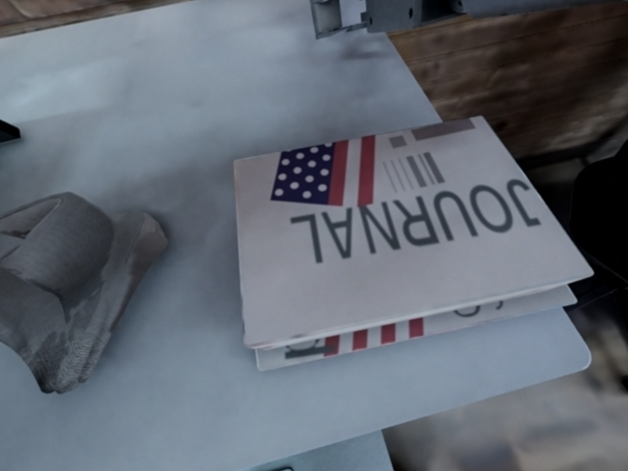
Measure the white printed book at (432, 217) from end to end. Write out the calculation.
Actual size ≈ 16.9 cm
Edges: (238, 257), (540, 196)
Size in pixels = √((540 - 238)² + (257 - 196)²) = 308 px
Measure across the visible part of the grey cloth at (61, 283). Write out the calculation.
Actual size ≈ 8.4 cm
Edges: (6, 250), (120, 318)
Size in pixels = √((120 - 6)² + (318 - 250)²) = 133 px
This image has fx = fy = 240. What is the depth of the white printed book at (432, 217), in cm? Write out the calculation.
Depth = focal length × actual size / size in pixels = 240 × 16.9 / 308 = 13.2 cm
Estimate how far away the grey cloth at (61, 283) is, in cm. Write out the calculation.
Depth = focal length × actual size / size in pixels = 240 × 8.4 / 133 = 15.2 cm
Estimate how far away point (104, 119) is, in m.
0.286
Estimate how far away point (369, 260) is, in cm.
12.6
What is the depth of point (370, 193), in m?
0.143
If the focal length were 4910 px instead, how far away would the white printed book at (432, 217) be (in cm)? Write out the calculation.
Depth = focal length × actual size / size in pixels = 4910 × 16.9 / 308 = 269.4 cm
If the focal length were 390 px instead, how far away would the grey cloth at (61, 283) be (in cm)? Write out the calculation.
Depth = focal length × actual size / size in pixels = 390 × 8.4 / 133 = 24.6 cm
